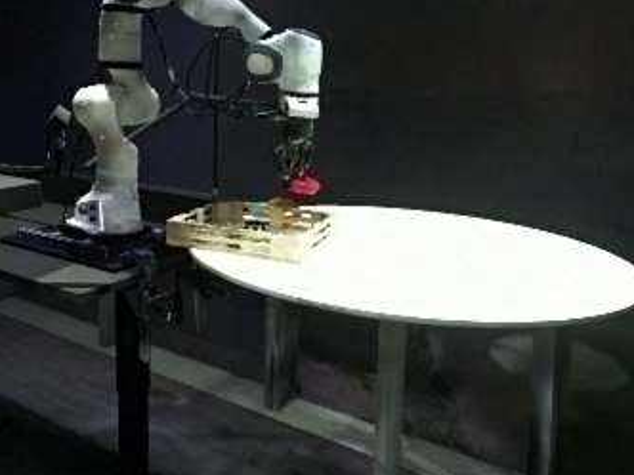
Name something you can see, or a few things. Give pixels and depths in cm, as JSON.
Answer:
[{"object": "slotted wooden tray", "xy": [293, 239], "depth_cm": 132.7}]

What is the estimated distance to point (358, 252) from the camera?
1460 millimetres

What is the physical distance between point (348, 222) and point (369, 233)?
125 millimetres

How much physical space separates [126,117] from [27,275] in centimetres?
46.9

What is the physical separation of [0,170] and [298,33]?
2.279 feet

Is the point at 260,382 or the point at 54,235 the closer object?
the point at 54,235

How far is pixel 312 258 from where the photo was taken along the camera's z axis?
4.553ft

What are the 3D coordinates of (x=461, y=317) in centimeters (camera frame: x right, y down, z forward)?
(21.0, 11.4, 111.5)

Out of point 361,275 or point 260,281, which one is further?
point 361,275

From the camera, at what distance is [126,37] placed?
5.158 ft

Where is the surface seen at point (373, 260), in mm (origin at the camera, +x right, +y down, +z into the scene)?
(104, 40, 1408)

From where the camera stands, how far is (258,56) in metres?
1.419

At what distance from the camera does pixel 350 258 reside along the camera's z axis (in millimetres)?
1410

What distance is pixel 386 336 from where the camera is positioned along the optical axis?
1562 mm

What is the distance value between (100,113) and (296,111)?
20.95 inches

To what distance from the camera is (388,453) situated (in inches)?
64.04

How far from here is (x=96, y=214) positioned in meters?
1.684

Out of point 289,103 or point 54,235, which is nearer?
point 289,103
